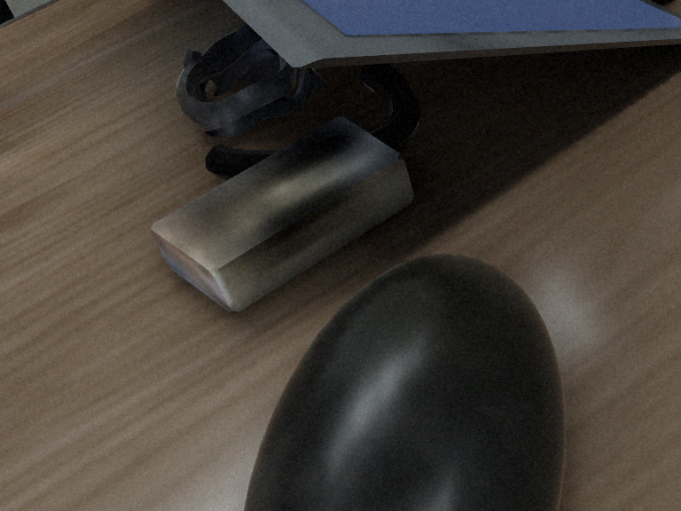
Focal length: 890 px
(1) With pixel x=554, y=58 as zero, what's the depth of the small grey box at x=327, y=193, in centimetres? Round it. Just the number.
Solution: -5
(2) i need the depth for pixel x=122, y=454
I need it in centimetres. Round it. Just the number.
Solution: 24
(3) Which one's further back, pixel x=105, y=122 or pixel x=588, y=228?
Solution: pixel x=105, y=122
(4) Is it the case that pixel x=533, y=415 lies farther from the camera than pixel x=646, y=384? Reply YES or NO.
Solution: NO.
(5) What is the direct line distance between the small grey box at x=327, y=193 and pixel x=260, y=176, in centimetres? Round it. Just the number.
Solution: 3
